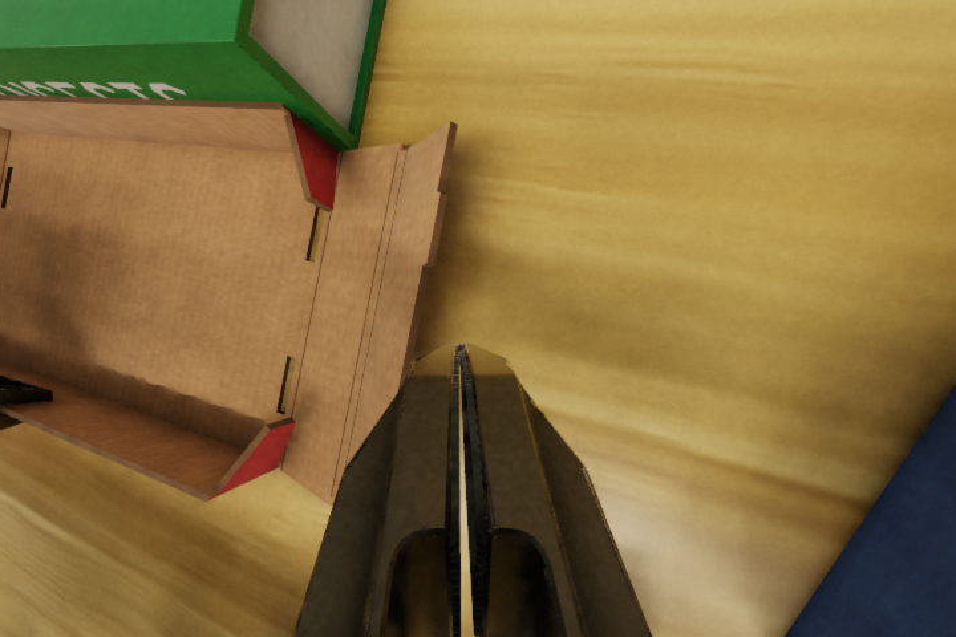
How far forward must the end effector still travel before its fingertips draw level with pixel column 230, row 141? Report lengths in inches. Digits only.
4.1
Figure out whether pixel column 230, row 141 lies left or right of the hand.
left
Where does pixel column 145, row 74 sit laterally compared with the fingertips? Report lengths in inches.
left: 4.2
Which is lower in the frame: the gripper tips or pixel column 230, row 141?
the gripper tips
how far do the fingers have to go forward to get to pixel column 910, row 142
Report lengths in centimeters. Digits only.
4.2
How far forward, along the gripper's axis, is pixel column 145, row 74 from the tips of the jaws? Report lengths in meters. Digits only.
0.071
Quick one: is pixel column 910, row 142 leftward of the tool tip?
nope
